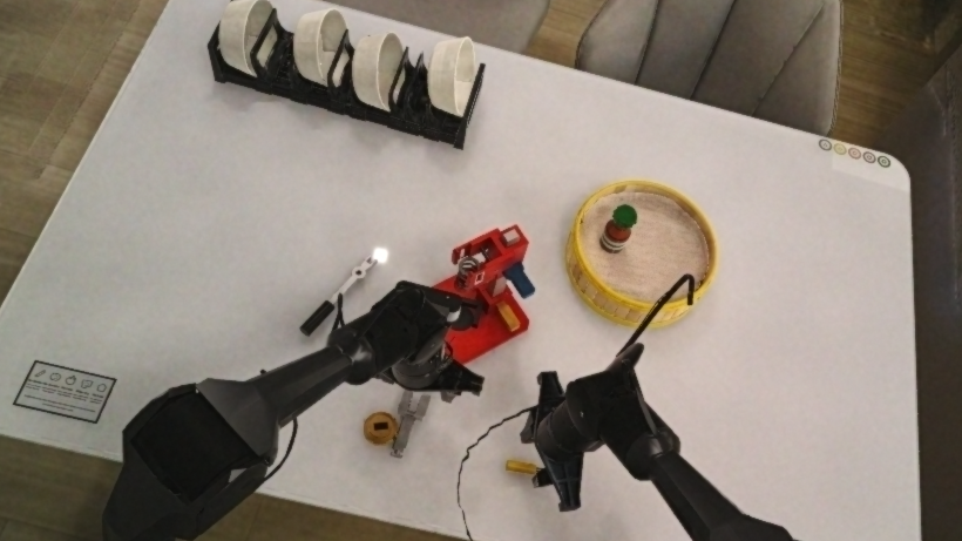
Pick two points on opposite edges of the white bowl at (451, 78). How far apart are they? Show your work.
Physical size ≈ 10.3 cm
Opposite edges: (451, 40), (451, 113)
Size in the image = 113 − 40 = 73 px
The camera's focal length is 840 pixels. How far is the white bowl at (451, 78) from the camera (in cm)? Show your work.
Depth = focal length × physical size ÷ size in the image = 840 × 10.3 ÷ 73 = 118.5 cm
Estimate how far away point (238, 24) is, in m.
1.19
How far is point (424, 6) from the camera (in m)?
1.77
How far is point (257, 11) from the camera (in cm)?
127.1
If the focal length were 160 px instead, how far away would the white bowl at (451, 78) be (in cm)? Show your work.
Depth = focal length × physical size ÷ size in the image = 160 × 10.3 ÷ 73 = 22.6 cm
